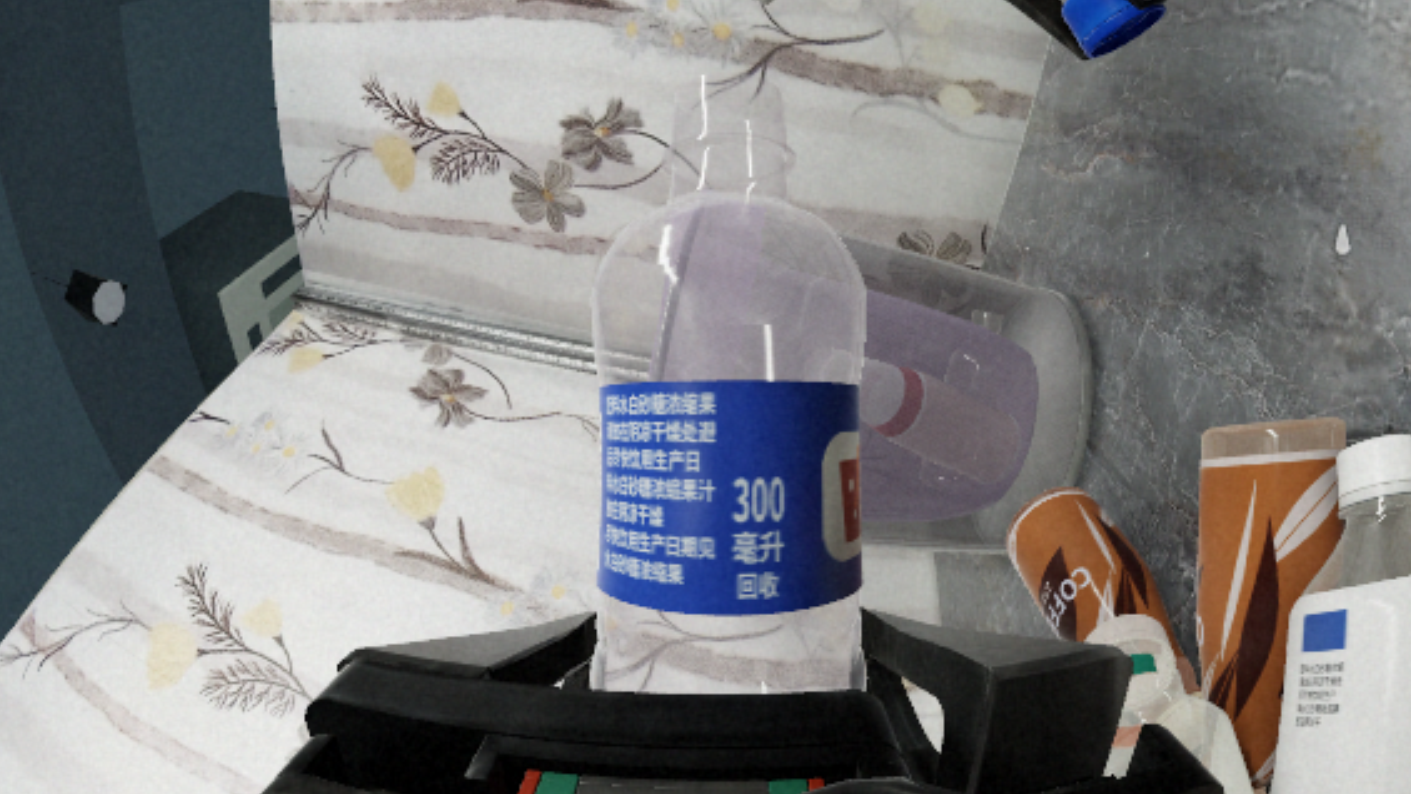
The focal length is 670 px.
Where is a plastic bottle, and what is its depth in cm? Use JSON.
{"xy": [755, 468], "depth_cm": 11.4}
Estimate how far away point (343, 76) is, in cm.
74.7
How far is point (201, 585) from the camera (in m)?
0.507
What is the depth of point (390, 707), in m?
0.060
